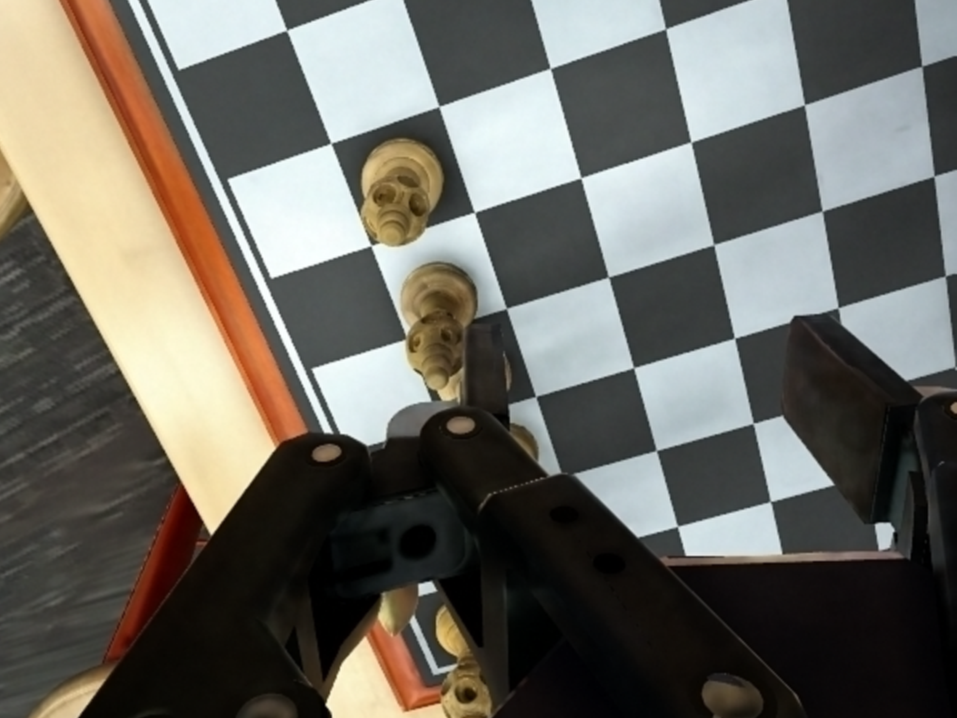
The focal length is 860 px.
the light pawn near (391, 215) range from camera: 247 mm
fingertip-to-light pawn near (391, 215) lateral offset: left by 55 mm
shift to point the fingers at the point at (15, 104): left by 198 mm, up by 21 mm
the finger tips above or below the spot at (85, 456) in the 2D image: above
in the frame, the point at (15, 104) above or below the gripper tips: above
